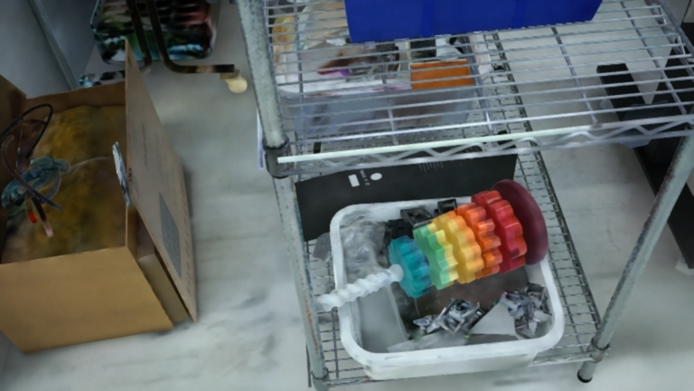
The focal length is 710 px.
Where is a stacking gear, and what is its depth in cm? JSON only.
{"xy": [410, 262], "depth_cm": 112.8}
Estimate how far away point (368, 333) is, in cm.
130.4
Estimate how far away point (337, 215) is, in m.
1.309
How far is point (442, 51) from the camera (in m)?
1.427
